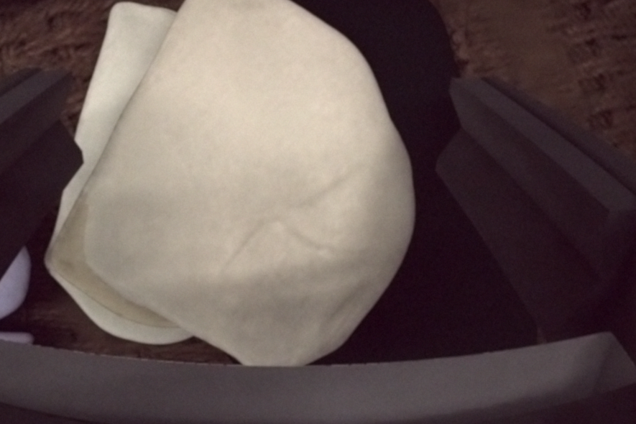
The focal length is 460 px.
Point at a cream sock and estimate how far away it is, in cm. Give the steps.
Location: (215, 221)
Edge pixels: (183, 329), (344, 37)
Apparent size = √((344 − 183)² + (329 − 37)²) = 333 px
Real size ≈ 7.8 cm
Distance from the camera = focal length × real size / apparent size = 460 × 7.8 / 333 = 10.8 cm
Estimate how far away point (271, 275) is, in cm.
10.6
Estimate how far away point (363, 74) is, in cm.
10.2
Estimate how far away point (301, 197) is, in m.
0.100
